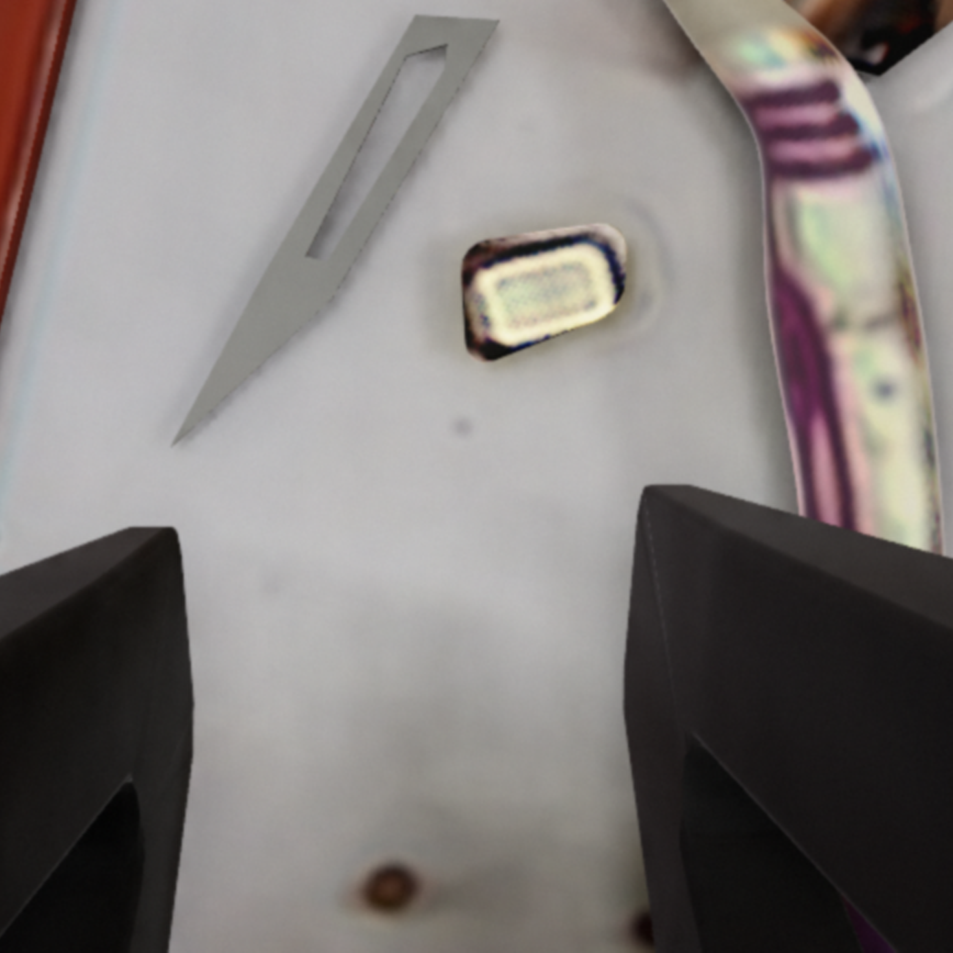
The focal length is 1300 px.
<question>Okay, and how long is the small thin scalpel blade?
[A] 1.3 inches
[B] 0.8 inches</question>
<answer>A</answer>
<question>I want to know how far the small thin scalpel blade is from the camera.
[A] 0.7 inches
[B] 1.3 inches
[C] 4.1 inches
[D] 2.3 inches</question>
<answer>C</answer>
